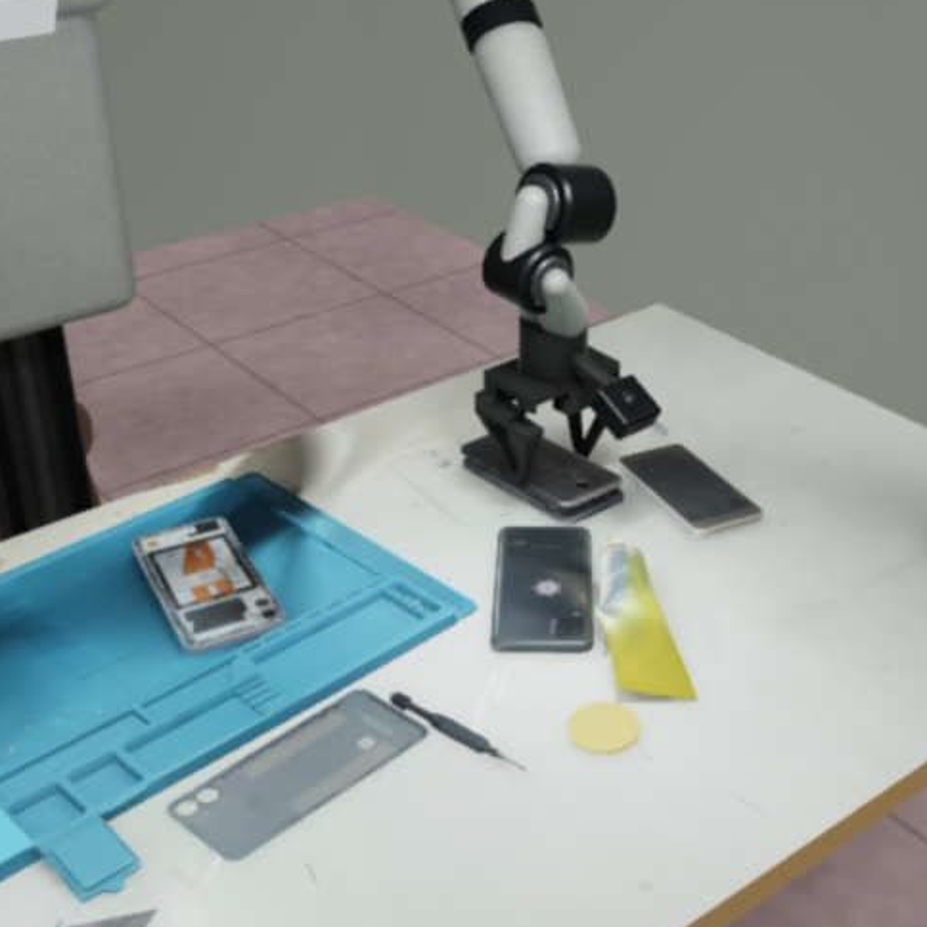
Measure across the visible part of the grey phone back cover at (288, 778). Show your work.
Physical span ≈ 16.4 cm
Endpoints: (196, 836), (400, 710)
Span in the image = √((400 − 196)² + (836 − 710)²) = 240 px
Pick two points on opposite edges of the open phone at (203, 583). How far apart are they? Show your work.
Physical span ≈ 8.1 cm
Endpoints: (160, 606), (250, 560)
Span in the image = √((250 − 160)² + (606 − 560)²) = 101 px
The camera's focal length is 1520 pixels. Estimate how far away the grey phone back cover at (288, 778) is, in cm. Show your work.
Depth = focal length × physical span ÷ span in the image = 1520 × 16.4 ÷ 240 = 103.9 cm
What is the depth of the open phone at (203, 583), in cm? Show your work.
Depth = focal length × physical span ÷ span in the image = 1520 × 8.1 ÷ 101 = 121.9 cm
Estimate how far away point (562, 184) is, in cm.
116.7
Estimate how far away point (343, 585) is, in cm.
119.2
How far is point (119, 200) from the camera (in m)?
1.374
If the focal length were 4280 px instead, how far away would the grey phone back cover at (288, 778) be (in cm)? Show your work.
Depth = focal length × physical span ÷ span in the image = 4280 × 16.4 ÷ 240 = 292.5 cm
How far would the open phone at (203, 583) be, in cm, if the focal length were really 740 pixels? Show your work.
Depth = focal length × physical span ÷ span in the image = 740 × 8.1 ÷ 101 = 59.3 cm
